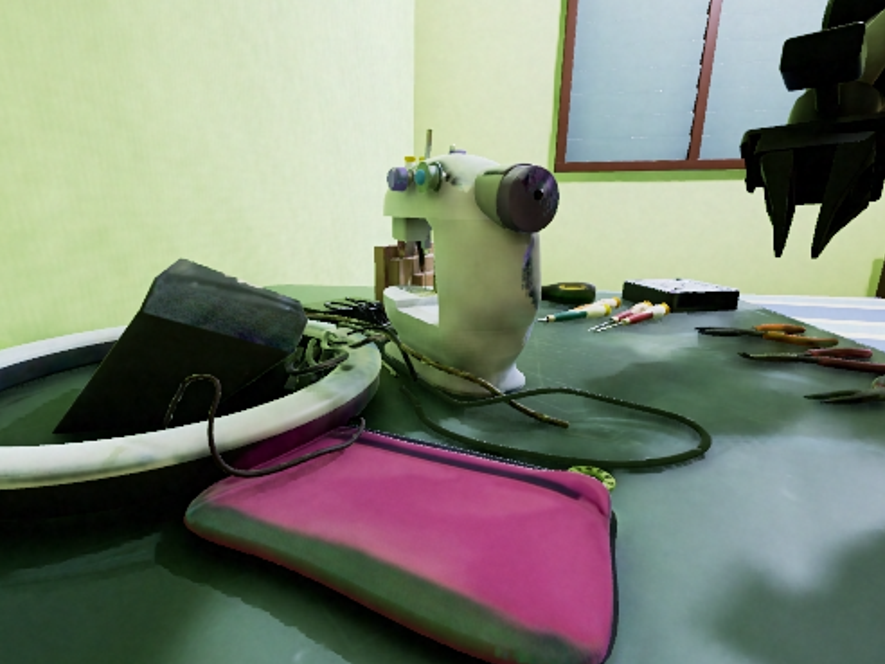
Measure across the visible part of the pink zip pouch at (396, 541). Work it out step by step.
Real size ≈ 15.7 cm
Edges: (188, 506), (616, 579)
Size in pixels = √((616 − 188)² + (579 − 506)²) = 434 px
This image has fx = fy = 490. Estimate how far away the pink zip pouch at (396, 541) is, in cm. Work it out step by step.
Distance = focal length × real size / size in pixels = 490 × 15.7 / 434 = 17.7 cm
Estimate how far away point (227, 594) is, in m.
0.168
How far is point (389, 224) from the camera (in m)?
1.899
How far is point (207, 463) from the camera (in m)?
0.207
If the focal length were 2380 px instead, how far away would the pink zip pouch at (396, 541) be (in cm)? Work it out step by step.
Distance = focal length × real size / size in pixels = 2380 × 15.7 / 434 = 86.1 cm
